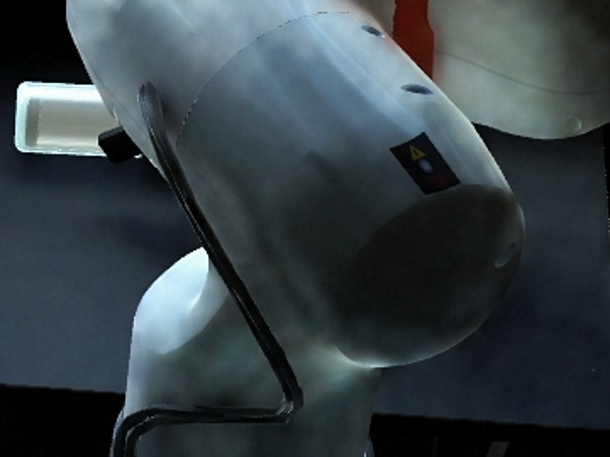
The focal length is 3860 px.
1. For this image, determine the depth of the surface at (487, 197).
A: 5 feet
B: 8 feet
A
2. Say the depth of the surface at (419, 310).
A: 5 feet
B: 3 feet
A
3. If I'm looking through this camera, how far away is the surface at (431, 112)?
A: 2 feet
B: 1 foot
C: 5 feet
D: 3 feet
C
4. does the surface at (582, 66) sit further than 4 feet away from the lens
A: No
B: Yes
B
